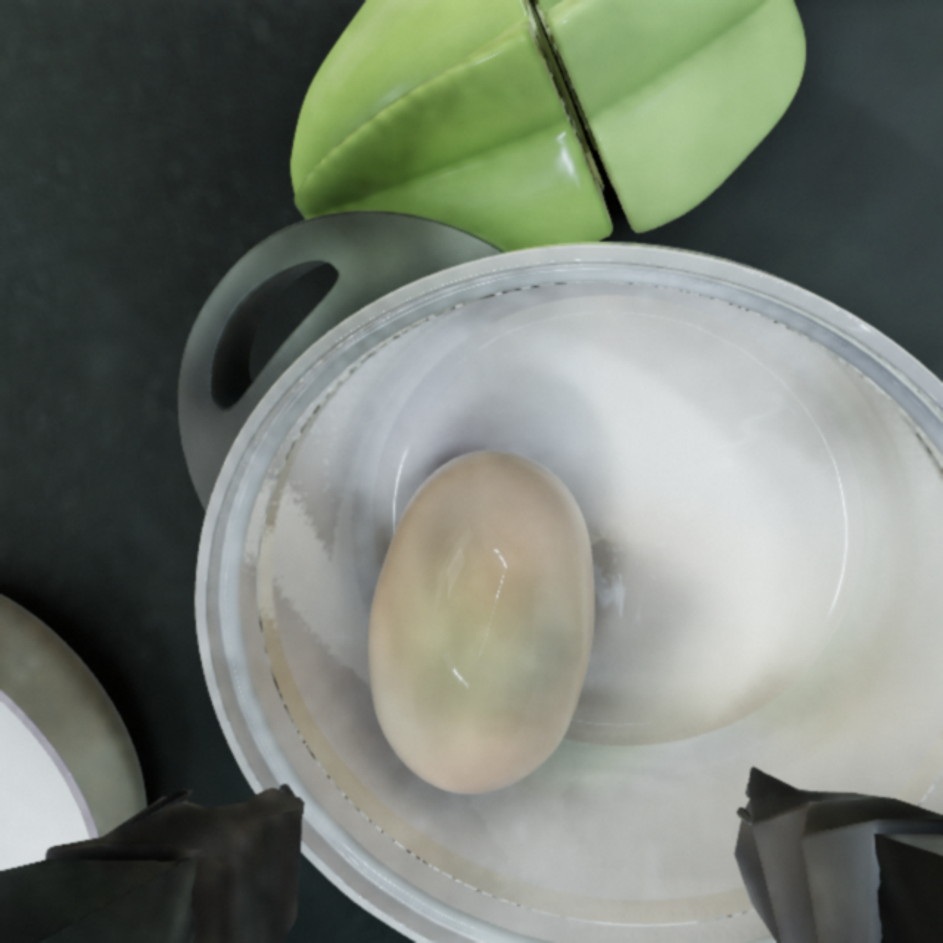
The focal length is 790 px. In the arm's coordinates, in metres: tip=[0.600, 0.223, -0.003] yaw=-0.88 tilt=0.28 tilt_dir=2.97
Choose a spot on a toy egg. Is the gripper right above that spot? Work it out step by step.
Toy egg: pixel (497, 625)
Spot straight below the gripper: (554, 648)
Error right in the picture ≈ -0.008 m
Error up in the picture ≈ 0.006 m
Picture right, in the arm's axes = (cos(yaw), sin(yaw)) = (cos(-0.88), sin(-0.88)) = (0.637, -0.771)
Picture up, in the arm's axes = (-sin(yaw), cos(yaw)) = (0.771, 0.637)
Move = error right * picture right + error up * picture up = -0.008 * (0.637, -0.771) + 0.006 * (0.771, 0.637) = (0.000, 0.010) m
Target = tip + move = (0.600, 0.223) + (0.000, 0.010) = (0.600, 0.233) m
Distance to move = sqrt(0.000^2 + 0.010^2) = 0.010 m
Lined up (within 0.02 m)? 0.010 < 0.02, so yes
